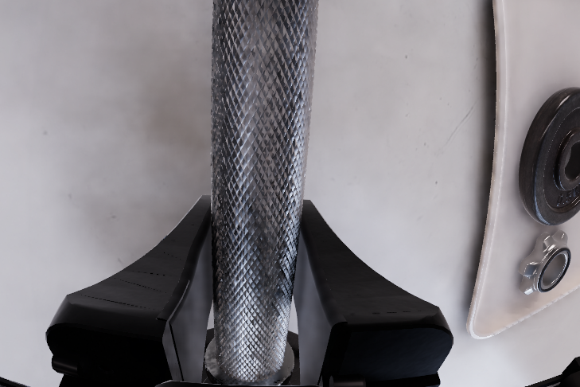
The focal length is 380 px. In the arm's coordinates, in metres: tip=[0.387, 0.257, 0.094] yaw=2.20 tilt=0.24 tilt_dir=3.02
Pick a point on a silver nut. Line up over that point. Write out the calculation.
Silver nut: at (549, 252)
Going straight down, the gripper lands at: (241, 176)
Gap right in the picture ≈ 0.213 m
Gap up in the picture ≈ -0.060 m
Picture right, in the arm's axes = (cos(yaw), sin(yaw)) = (cos(2.20), sin(2.20)) = (-0.589, 0.808)
Picture up, in the arm's axes = (-sin(yaw), cos(yaw)) = (-0.808, -0.589)
Move = gap right · picture right + gap up · picture up = 0.213 · (-0.589, 0.808) + (-0.060) · (-0.808, -0.589) = (-0.077, 0.207) m
Target = tip + move = (0.387, 0.257) + (-0.077, 0.207) = (0.310, 0.464) m
Distance to move = √((-0.077)² + 0.207²) = 0.221 m
Lined up already (within 0.02 m)? 0.221 ≥ 0.02, so no
